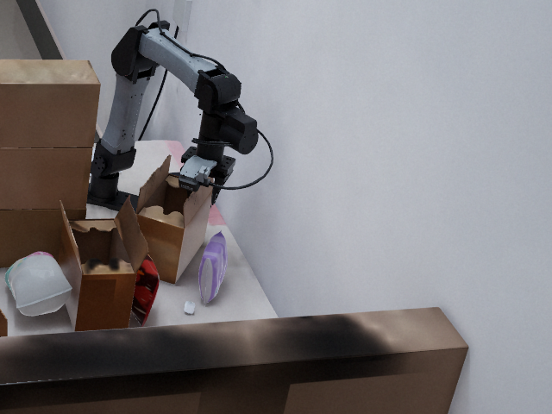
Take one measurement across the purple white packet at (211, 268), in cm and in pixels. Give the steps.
Real span ~ 15.2 cm
Edge pixels: (203, 301), (222, 233)
Apparent span = sqrt((222 - 203)**2 + (301 - 233)**2) = 71 px
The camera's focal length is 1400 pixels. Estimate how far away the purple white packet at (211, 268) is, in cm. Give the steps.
Distance = focal length * real span / apparent span = 1400 * 15.2 / 71 = 299.7 cm
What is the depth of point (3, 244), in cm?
285.8
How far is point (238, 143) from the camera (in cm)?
279.6
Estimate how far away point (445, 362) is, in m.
2.17
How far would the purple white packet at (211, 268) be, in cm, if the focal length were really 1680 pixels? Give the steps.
Distance = focal length * real span / apparent span = 1680 * 15.2 / 71 = 359.7 cm
